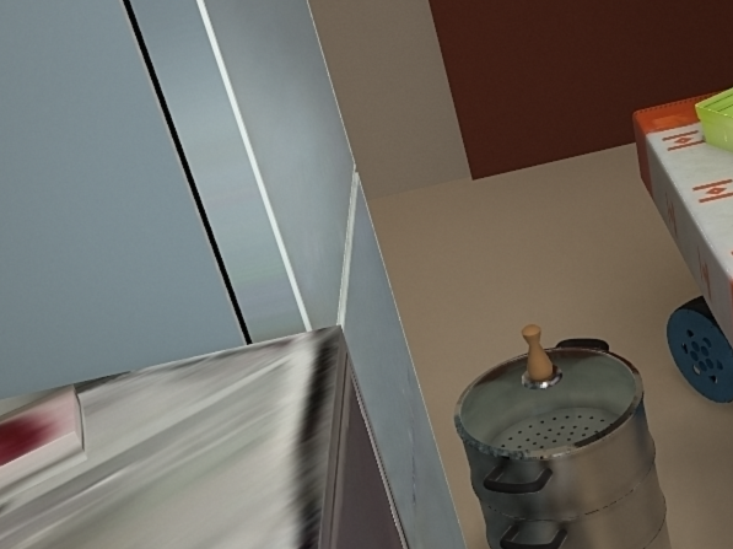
The spot at 241,152 is how far from the camera?
(A) 104 cm
(B) 157 cm
(C) 356 cm
(D) 236 cm
Answer:
(A)
Compute the depth of the steamer tier at 634,522 in camera coordinates.
(A) 1069 cm
(B) 305 cm
(C) 571 cm
(D) 163 cm
Answer:
(D)
the spot at 669,335 vs the spot at 546,510, which is further away
(A) the spot at 669,335
(B) the spot at 546,510
Answer:
(A)
Distance from camera to the spot at 308,213: does it exceed 50 cm?
(A) No
(B) Yes
Answer:
(B)
Can you tell how far the spot at 352,242 is from the camera?
(A) 71 cm
(B) 148 cm
Answer:
(B)
Which sits closer to the camera, the spot at 511,505 or the spot at 292,127, in this frame?
(A) the spot at 511,505
(B) the spot at 292,127
Answer:
(B)
distance from the steamer tier at 634,522 to the spot at 292,127?
(A) 51 cm
(B) 35 cm
(C) 75 cm
Answer:
(C)
